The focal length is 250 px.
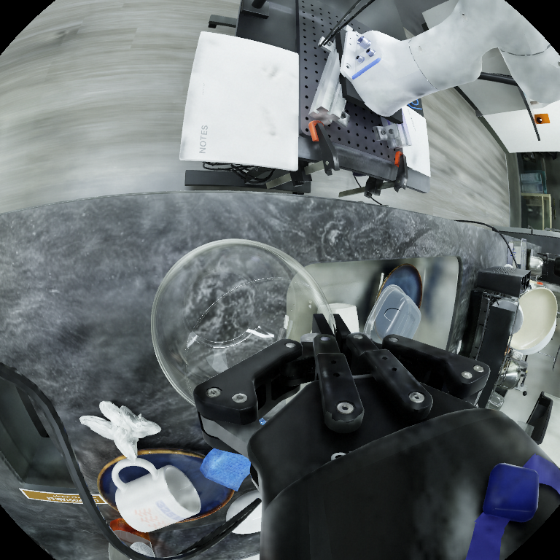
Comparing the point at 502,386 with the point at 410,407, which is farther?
the point at 502,386

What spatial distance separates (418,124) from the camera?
1.788 feet

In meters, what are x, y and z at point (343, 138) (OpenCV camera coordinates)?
(0.129, -0.285, 0.432)

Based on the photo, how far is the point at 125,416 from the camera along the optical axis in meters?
0.22

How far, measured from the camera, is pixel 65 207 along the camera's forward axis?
0.17 metres

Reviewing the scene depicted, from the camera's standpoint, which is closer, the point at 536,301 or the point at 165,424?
the point at 165,424

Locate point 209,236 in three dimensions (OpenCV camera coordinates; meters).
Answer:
(-0.074, -0.046, 0.250)

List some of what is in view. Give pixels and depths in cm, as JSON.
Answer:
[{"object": "crumpled white paper towel", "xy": [120, 432], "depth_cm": 20.5}, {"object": "white printed mug", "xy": [152, 505], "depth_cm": 18.3}]

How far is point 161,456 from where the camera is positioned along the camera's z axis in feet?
0.82

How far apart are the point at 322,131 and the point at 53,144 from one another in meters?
1.18

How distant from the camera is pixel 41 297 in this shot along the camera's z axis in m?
0.17

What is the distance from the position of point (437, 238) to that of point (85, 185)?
4.130 ft

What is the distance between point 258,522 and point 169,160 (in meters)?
1.27

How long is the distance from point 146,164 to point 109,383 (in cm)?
99.2

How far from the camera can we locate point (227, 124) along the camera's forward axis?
33.9 cm

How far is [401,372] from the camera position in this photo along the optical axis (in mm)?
80

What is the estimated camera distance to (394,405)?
6.9 centimetres

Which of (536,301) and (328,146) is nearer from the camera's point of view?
(328,146)
